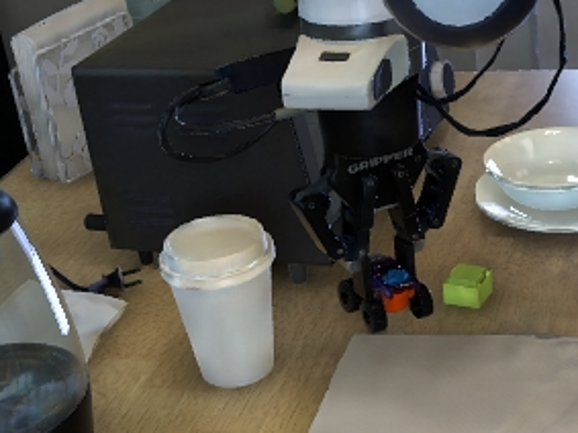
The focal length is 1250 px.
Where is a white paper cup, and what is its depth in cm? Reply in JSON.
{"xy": [235, 358], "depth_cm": 97.4}
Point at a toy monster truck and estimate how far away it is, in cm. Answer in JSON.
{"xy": [382, 270], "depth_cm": 96.9}
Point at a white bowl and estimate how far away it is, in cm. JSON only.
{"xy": [544, 156], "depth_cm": 123.4}
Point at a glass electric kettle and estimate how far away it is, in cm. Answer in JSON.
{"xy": [9, 391], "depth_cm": 84.6}
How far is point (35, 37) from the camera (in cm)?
135.1
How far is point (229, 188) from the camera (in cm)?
110.8
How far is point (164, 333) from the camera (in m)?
1.084
